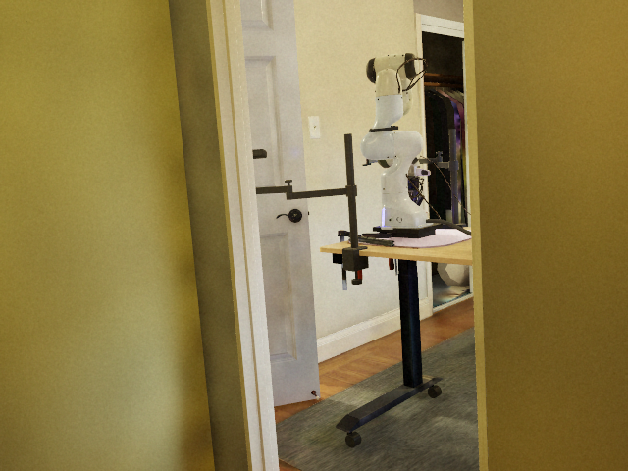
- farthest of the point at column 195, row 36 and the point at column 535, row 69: the point at column 195, row 36
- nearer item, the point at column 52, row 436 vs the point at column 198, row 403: the point at column 52, row 436
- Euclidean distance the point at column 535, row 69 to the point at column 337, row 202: 2.5 m
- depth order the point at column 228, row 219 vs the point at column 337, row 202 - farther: the point at column 337, row 202
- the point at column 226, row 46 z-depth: 1.6 m
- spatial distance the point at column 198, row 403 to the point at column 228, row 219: 0.6 m
